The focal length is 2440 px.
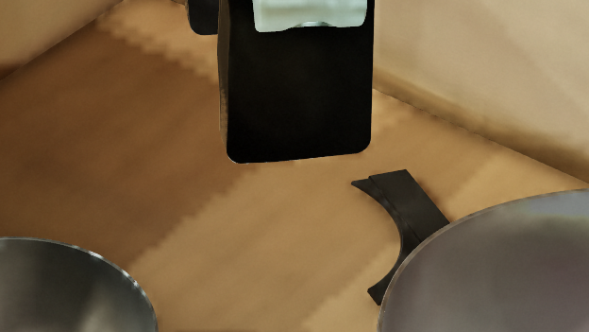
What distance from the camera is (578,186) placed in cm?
52.8

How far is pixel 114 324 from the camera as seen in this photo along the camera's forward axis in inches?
18.08

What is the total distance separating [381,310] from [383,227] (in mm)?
96

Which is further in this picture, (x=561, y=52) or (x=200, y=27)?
(x=561, y=52)

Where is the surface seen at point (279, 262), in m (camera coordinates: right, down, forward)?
(-0.003, 0.020, 0.505)

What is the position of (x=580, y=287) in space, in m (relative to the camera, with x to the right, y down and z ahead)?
(0.054, 0.023, 0.458)

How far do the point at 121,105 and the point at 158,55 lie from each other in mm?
22

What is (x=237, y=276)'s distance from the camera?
1.644 feet

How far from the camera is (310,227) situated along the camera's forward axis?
51.5cm

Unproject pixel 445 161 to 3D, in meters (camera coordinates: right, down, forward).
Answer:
(0.033, -0.001, 0.534)

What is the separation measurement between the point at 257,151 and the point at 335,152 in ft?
0.04

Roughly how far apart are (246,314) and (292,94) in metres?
0.14

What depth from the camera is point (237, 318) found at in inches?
19.31

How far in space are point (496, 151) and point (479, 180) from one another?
1.1cm

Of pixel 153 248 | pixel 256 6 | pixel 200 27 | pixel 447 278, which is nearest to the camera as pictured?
pixel 256 6

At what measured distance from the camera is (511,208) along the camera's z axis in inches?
17.47

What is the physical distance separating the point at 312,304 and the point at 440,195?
0.05 m

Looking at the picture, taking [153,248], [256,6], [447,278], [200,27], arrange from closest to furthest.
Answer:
[256,6]
[200,27]
[447,278]
[153,248]

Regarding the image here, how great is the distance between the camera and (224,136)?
0.36m

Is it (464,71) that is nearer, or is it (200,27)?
(200,27)

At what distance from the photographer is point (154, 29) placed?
0.57 m

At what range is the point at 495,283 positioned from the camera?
17.73 inches

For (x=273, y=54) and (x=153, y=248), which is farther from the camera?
(x=153, y=248)
